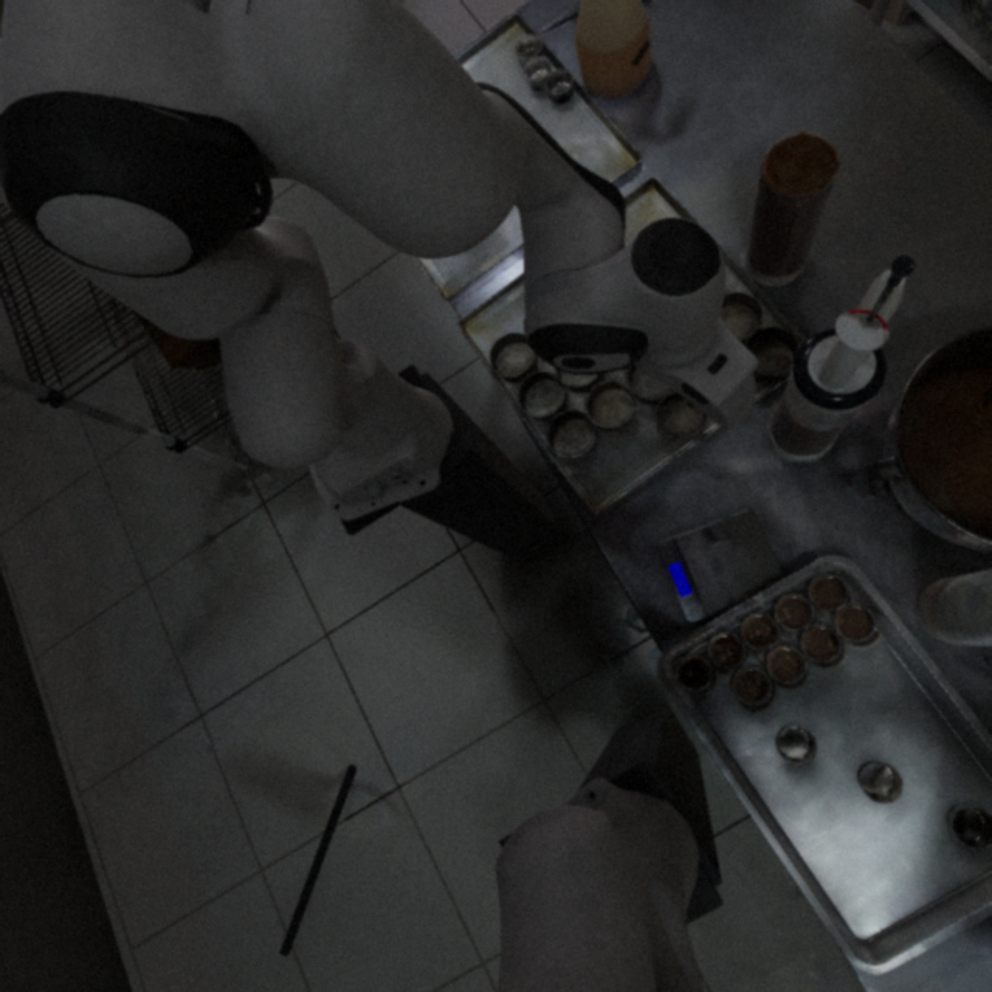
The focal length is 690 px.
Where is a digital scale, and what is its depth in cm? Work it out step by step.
Location: (713, 557)
Opposite edges: (671, 585), (770, 544)
Apparent size = √((770 - 671)² + (585 - 544)²) = 107 px
Actual size ≈ 12.8 cm
Depth = focal length · actual size / apparent size = 690 · 12.8 / 107 = 82.5 cm
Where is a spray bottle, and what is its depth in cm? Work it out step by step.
Location: (623, 50)
Opposite edges: (575, 48), (650, 48)
Apparent size = 650 - 575 = 75 px
Actual size ≈ 10.5 cm
Depth = focal length · actual size / apparent size = 690 · 10.5 / 75 = 96.6 cm
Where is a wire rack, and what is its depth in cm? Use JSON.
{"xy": [55, 396], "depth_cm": 134.5}
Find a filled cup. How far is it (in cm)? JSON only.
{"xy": [822, 640], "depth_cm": 79.5}
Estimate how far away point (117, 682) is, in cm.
209.5
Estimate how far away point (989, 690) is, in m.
0.760
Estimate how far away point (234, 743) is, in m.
1.960
